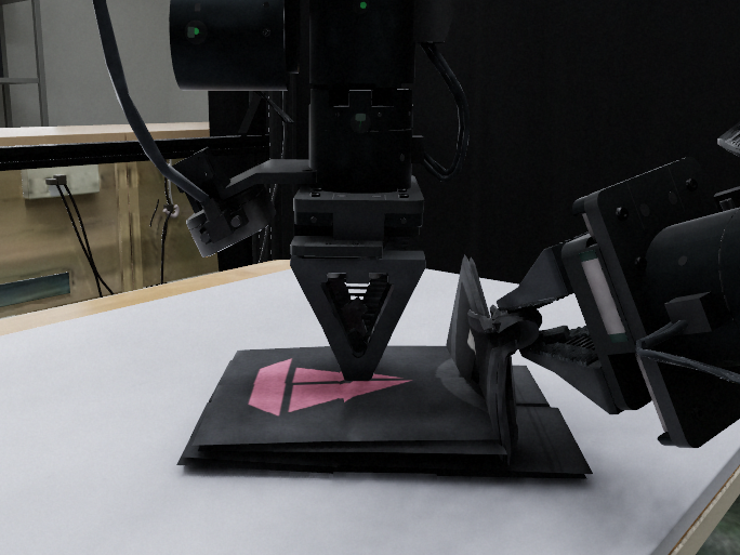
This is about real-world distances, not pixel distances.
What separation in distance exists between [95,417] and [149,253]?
165.5cm

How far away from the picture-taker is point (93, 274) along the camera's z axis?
1.922m

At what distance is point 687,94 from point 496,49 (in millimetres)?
360

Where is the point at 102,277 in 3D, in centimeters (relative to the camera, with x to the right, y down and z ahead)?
(-68.3, 0.0, 194.4)

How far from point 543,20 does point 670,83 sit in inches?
10.55

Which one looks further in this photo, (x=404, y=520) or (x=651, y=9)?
(x=651, y=9)

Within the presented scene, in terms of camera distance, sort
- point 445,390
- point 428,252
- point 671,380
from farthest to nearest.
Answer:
1. point 428,252
2. point 445,390
3. point 671,380

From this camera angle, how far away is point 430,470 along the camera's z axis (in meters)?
0.394

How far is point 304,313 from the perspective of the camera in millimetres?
691

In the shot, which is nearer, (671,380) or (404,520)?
(671,380)

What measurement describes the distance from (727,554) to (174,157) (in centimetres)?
130.5

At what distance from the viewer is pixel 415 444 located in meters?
0.390

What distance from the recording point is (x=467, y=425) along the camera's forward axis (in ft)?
1.312

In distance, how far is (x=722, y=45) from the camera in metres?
1.303

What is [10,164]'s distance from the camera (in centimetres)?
131.3

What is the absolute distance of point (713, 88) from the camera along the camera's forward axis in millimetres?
1326

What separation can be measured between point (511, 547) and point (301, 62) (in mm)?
1634

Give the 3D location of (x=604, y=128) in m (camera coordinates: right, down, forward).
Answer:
(0.417, -0.268, 1.425)

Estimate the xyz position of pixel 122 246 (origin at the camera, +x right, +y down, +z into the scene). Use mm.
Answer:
(-637, -81, 1965)

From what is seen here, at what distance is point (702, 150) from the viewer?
4.455ft

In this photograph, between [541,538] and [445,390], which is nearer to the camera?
[541,538]

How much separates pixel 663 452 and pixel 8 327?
54.6 centimetres

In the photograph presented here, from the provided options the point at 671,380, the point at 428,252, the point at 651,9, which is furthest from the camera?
the point at 428,252
